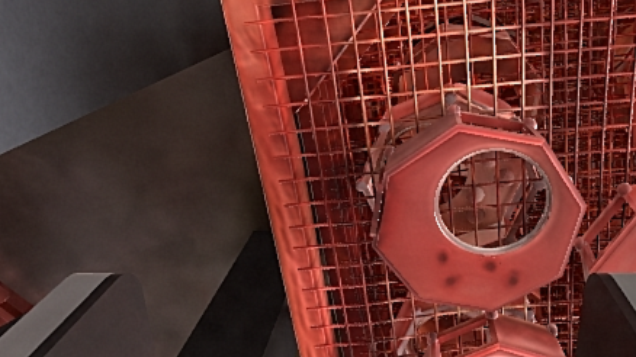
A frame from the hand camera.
Is the spot at (337, 5) more distant from the camera than 57 centimeters?

no

Give me the depth of the red mesh tray at (310, 28). Give it in cm. Tell me briefly.

It's about 33.3 centimeters away.

What distance is the spot at (421, 153) from the camera at (cm)? Tell me briefly.

28.5 centimeters, roughly.

Would the spot at (278, 100) be farther from the viewpoint than the spot at (167, 256)?

no

Estimate the camera's range to the spot at (61, 205). Give it in cm. Tell me briefly.

Somewhere near 137.5 centimeters.

Quick one: depth of the spot at (537, 140) (cm)? Tell me briefly.

Estimated at 27.1 centimeters.

